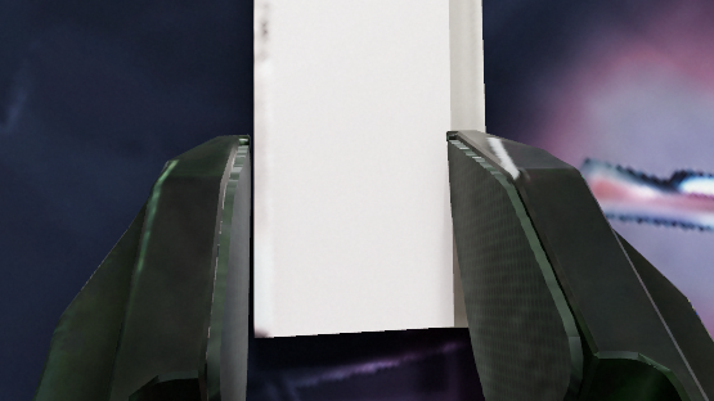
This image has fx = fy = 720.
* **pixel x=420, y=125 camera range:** 10 cm
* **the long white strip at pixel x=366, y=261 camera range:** 10 cm
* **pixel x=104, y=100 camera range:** 12 cm
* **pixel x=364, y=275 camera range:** 10 cm
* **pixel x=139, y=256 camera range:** 6 cm
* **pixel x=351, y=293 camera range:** 10 cm
